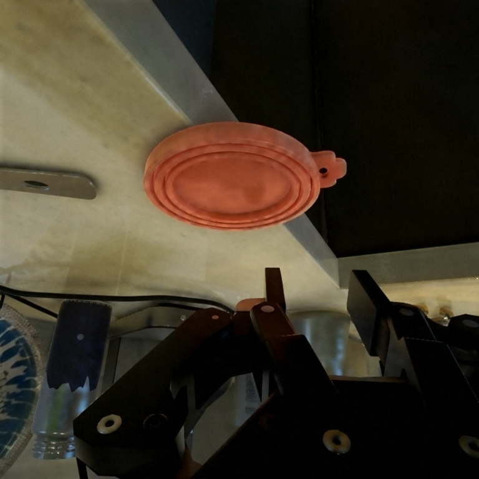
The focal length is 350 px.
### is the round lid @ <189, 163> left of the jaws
Yes

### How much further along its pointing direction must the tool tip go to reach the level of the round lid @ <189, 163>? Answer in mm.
11 mm

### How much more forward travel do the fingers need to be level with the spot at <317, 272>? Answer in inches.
6.5 in

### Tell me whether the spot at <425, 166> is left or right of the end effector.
Right

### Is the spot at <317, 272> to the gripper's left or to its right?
Right

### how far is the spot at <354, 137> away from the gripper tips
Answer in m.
0.381 m

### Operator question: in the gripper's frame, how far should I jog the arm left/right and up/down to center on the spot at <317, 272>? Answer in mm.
Right 35 mm / down 66 mm

